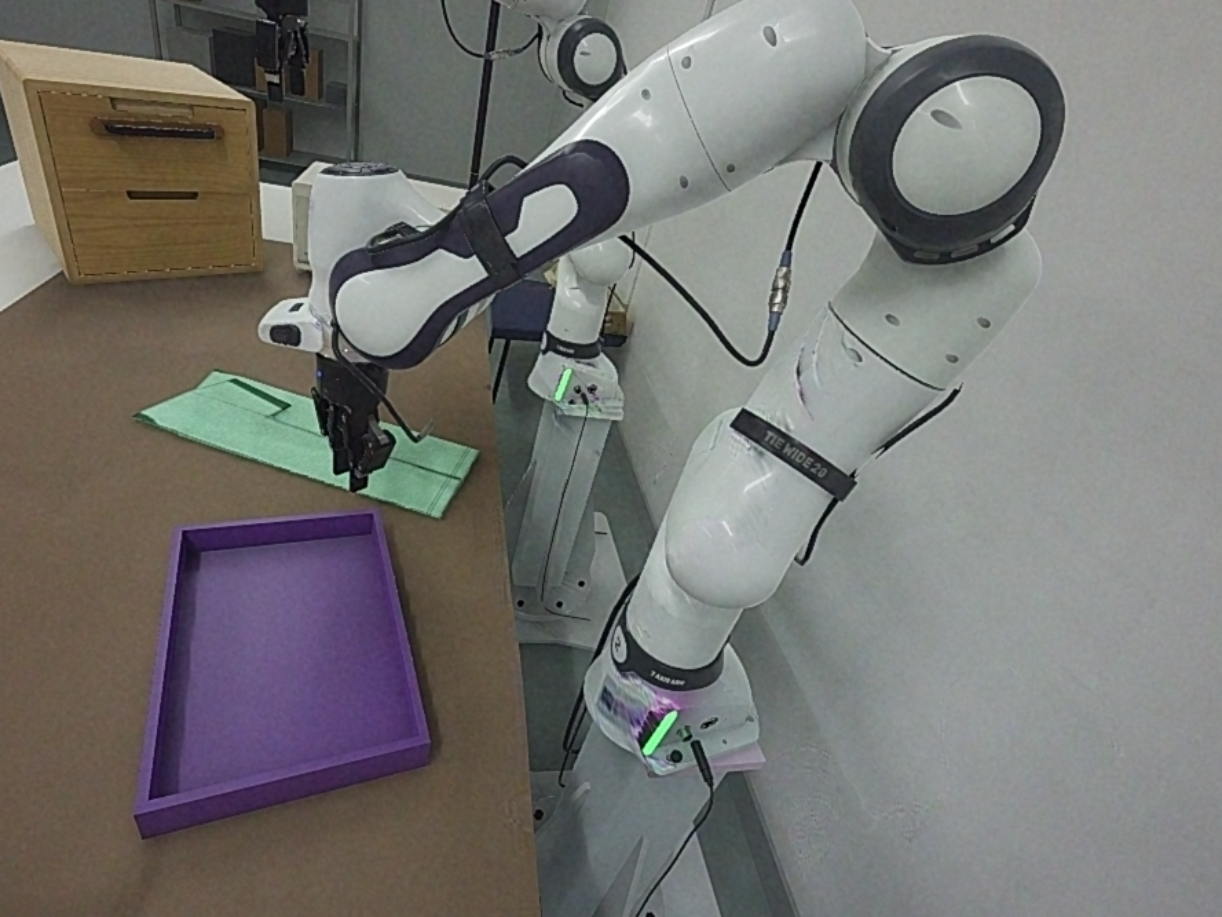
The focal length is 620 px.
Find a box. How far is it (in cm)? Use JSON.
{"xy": [251, 724], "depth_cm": 53.9}
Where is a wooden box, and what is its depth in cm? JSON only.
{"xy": [113, 163], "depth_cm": 104.9}
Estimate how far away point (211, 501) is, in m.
0.75
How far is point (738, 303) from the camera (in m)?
1.59
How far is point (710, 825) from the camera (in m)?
1.30
